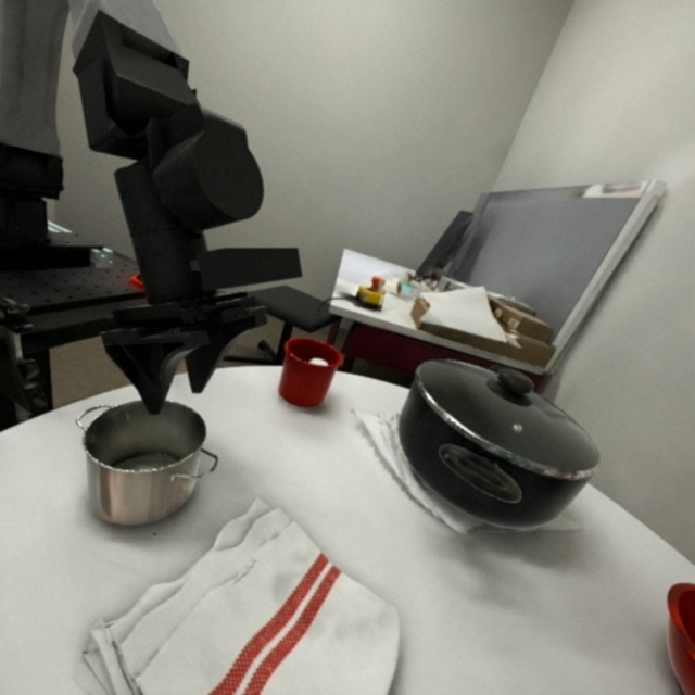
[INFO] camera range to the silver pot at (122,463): 34.0 cm.
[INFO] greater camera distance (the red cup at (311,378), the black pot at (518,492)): The red cup.
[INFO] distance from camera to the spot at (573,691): 27.8 cm.
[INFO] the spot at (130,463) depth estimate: 34.3 cm.
